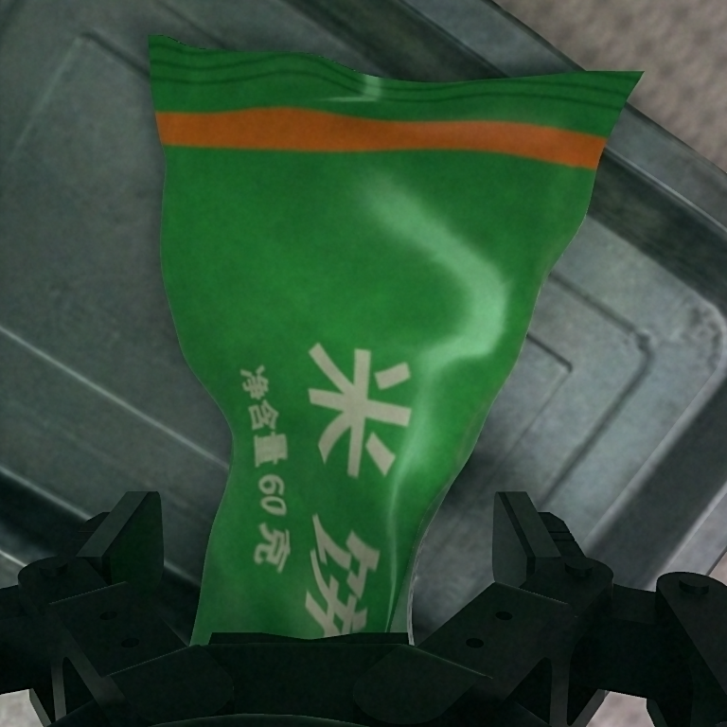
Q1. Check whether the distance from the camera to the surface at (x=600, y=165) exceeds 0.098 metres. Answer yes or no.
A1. Yes

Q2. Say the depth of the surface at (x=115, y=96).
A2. 0.192 metres, roughly.

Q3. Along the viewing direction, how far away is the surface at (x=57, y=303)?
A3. I'd estimate 0.203 metres.

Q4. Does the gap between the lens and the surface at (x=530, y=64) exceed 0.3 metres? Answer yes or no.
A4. No

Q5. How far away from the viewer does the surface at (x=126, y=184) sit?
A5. 0.197 metres, roughly.

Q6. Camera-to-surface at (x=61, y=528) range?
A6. Roughly 0.212 metres.

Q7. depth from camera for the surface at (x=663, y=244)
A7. Looks like 0.198 metres.

